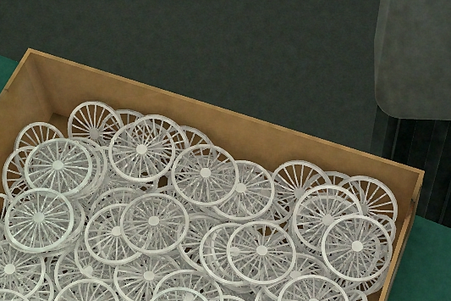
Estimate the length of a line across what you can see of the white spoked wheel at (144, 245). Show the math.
Actual size ≈ 8.4 cm
Edges: (88, 214), (182, 267)
Size in the image = √((182 - 88)² + (267 - 214)²) = 108 px
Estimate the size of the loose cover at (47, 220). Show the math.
Actual size ≈ 5.2 cm
Edges: (5, 220), (74, 220)
Size in the image = 74 - 5 = 69 px
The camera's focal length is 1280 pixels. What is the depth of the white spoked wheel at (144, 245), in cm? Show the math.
Distance from the camera = focal length × actual size / size in the image = 1280 × 8.4 / 108 = 99.6 cm
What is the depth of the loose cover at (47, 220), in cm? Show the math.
Distance from the camera = focal length × actual size / size in the image = 1280 × 5.2 / 69 = 96.5 cm
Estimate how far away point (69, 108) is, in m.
1.04
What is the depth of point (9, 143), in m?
1.00
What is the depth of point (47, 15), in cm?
203.3
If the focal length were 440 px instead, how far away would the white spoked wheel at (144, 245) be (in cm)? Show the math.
Distance from the camera = focal length × actual size / size in the image = 440 × 8.4 / 108 = 34.2 cm
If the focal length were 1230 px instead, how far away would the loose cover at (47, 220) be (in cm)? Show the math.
Distance from the camera = focal length × actual size / size in the image = 1230 × 5.2 / 69 = 92.7 cm
